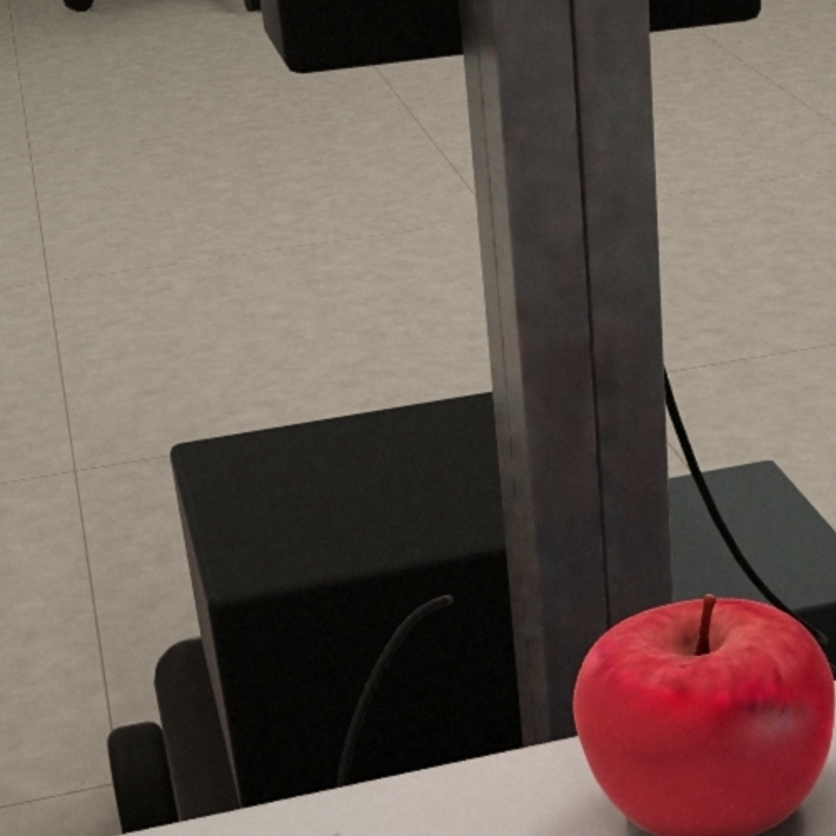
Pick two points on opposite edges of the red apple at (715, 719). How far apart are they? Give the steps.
Physical size ~ 7.5 cm
Endpoints: (584, 752), (833, 690)
Size in pixels = sqrt((833 - 584)**2 + (752 - 690)**2) = 257 px
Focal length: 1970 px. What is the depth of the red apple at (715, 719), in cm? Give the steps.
Distance from the camera = focal length * physical size / size in pixels = 1970 * 7.5 / 257 = 57.5 cm
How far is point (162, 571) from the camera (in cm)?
187.5
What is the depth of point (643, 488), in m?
1.08
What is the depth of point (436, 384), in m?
2.24
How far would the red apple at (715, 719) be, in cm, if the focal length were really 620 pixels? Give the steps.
Distance from the camera = focal length * physical size / size in pixels = 620 * 7.5 / 257 = 18.1 cm
